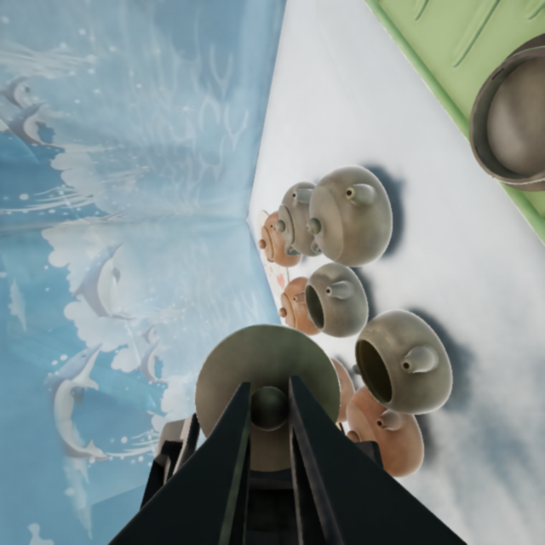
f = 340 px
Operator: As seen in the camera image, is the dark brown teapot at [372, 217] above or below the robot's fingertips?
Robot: above
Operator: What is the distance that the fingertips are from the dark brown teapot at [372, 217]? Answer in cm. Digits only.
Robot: 16.3
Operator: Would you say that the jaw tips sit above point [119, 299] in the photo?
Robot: no
